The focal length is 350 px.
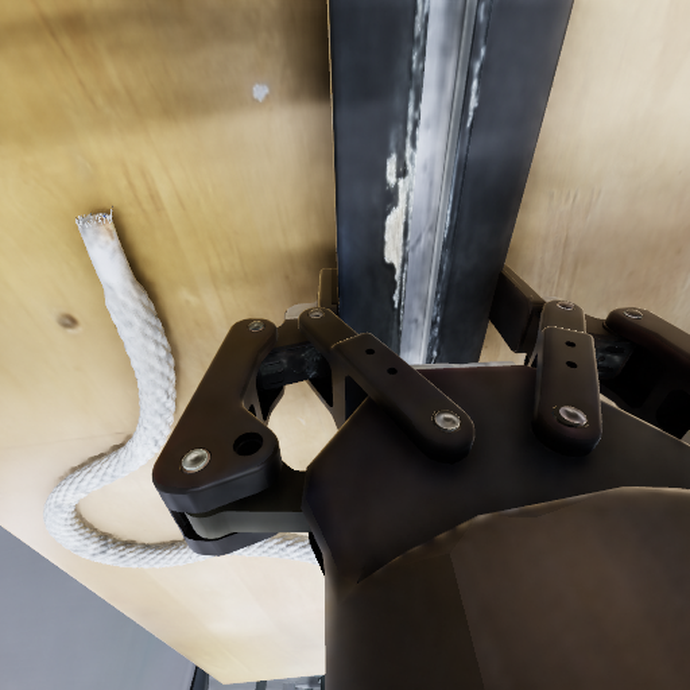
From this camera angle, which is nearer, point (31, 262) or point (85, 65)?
point (85, 65)

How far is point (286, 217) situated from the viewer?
0.481 feet

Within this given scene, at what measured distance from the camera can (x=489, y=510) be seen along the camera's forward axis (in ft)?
0.204

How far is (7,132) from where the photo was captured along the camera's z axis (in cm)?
12.5

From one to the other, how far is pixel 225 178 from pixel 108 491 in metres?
0.237

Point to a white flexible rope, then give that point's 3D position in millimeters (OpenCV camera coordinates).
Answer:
(158, 419), at (-99, 40, 189)

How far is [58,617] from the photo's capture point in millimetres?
500

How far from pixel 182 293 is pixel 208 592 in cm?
34.5

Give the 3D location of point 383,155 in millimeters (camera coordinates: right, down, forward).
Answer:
(12, -61, 115)

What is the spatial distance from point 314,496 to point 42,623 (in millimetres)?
668

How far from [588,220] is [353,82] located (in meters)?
0.116

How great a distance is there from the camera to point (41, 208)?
0.140m

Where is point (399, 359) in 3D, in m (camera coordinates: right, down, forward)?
(0.013, 0.003, 0.087)

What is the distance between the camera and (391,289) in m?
0.144

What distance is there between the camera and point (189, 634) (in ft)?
1.409

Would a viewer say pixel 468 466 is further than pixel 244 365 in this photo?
No

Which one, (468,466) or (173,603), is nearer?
(468,466)

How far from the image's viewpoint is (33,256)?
0.496ft
